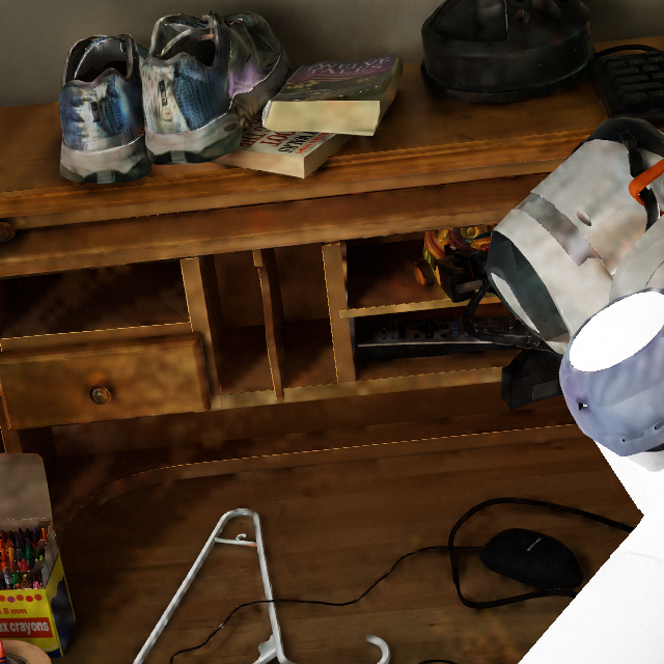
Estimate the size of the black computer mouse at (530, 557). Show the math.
Physical size ≈ 10.3 cm
Edges: (488, 542), (584, 577)
Size in pixels = √((584 - 488)² + (577 - 542)²) = 102 px
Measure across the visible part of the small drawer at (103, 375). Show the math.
Physical size ≈ 8.3 cm
Edges: (100, 341), (108, 420)
Size in pixels = √((108 - 100)² + (420 - 341)²) = 79 px
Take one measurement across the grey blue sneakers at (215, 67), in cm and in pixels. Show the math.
Physical size ≈ 13.8 cm
Edges: (213, 10), (220, 156)
Size in pixels = √((220 - 213)² + (156 - 10)²) = 146 px
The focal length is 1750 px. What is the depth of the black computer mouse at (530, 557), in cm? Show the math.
Distance = focal length · physical size / size in pixels = 1750 · 10.3 / 102 = 176.7 cm
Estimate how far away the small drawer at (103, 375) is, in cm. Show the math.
Distance = focal length · physical size / size in pixels = 1750 · 8.3 / 79 = 183.9 cm
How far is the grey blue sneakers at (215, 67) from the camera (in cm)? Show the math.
Distance = focal length · physical size / size in pixels = 1750 · 13.8 / 146 = 165.4 cm
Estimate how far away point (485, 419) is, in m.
1.94
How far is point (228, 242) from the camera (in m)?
1.63
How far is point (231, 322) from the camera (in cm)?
189.5
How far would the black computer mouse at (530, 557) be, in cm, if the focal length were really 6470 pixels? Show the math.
Distance = focal length · physical size / size in pixels = 6470 · 10.3 / 102 = 653.3 cm
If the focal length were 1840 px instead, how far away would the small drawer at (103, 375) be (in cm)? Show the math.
Distance = focal length · physical size / size in pixels = 1840 · 8.3 / 79 = 193.3 cm
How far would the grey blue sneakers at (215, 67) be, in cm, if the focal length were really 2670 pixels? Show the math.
Distance = focal length · physical size / size in pixels = 2670 · 13.8 / 146 = 252.4 cm
